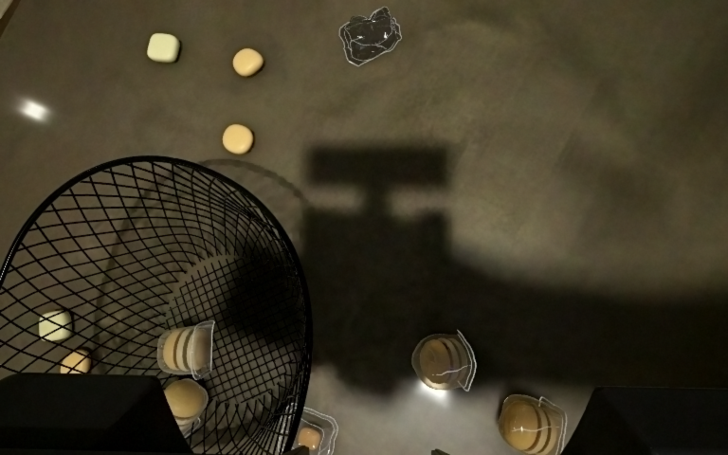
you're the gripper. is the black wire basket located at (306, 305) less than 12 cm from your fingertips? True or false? True.
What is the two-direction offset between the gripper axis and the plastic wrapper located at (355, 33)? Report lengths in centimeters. Left by 1.4 cm, up by 16.6 cm.
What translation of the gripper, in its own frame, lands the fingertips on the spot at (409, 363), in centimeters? Right by 2.7 cm, down by 5.5 cm, forward by 12.2 cm.
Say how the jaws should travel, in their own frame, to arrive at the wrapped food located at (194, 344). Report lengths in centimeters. Left by 12.0 cm, down by 3.8 cm, forward by 11.6 cm.
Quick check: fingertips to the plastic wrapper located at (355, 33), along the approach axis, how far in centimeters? 22.4 cm.
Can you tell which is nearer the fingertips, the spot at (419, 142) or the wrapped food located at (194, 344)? The wrapped food located at (194, 344).
